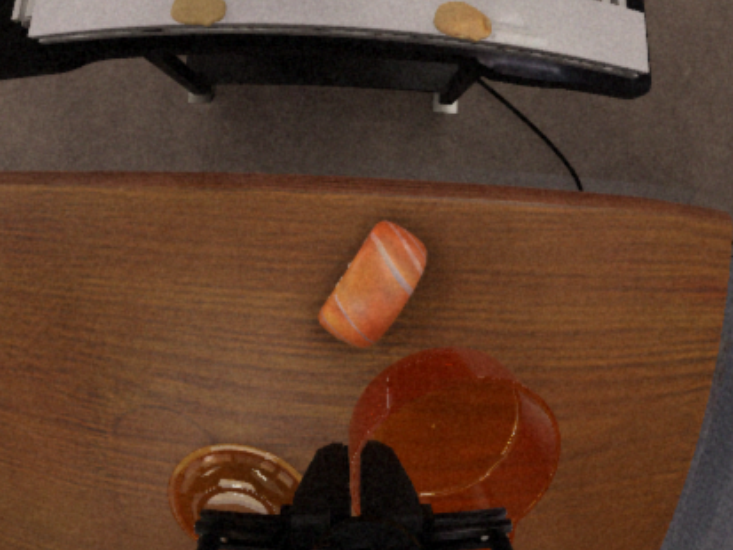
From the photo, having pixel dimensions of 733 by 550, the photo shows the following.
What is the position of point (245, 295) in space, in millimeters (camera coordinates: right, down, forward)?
(-60, 11, 232)

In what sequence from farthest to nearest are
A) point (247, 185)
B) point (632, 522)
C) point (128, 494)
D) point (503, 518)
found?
point (632, 522) > point (128, 494) > point (247, 185) > point (503, 518)

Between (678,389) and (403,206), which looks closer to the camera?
(403,206)

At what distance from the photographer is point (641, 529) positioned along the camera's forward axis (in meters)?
0.270

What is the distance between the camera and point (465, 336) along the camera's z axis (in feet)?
0.790

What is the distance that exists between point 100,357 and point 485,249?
0.707ft

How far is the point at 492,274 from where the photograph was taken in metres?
0.237

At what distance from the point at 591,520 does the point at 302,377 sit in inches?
8.49

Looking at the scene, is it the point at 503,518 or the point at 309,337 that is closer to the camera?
the point at 503,518

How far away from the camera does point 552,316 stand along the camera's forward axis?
242 millimetres

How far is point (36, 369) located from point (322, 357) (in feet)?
0.571

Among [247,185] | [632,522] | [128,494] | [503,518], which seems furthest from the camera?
[632,522]

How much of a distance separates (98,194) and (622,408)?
1.057 feet

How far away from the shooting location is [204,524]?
5.16 inches

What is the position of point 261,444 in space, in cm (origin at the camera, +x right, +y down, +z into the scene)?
(-5.6, 9.3, 24.4)

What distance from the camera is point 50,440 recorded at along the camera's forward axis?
240 mm

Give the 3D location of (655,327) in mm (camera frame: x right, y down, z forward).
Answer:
(172, 34, 247)

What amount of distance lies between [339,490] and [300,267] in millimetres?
117

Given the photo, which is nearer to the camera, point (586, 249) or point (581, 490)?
point (586, 249)

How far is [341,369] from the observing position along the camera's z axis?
0.240 meters

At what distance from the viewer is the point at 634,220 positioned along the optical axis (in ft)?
0.778

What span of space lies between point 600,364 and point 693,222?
0.337 ft

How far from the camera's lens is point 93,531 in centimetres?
25.0
